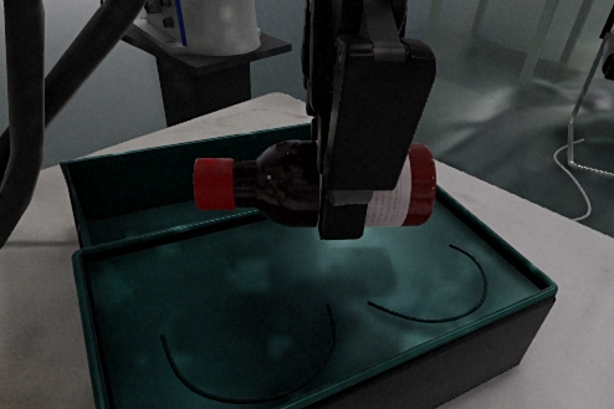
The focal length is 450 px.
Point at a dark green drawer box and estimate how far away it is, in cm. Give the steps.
Location: (213, 367)
Edges: (94, 403), (555, 297)
Span in pixels = √((555 - 94)² + (403 - 297)²) = 473 px
Actual span ≈ 23.6 cm
Depth = focal length × actual span / span in pixels = 450 × 23.6 / 473 = 22.5 cm
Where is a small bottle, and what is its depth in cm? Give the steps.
Location: (288, 187)
Edges: (277, 143), (277, 223)
Span in pixels = 223 - 143 = 80 px
Actual span ≈ 3.8 cm
Depth = focal length × actual span / span in pixels = 450 × 3.8 / 80 = 21.4 cm
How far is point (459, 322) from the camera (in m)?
0.24
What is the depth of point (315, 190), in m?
0.21
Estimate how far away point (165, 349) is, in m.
0.21
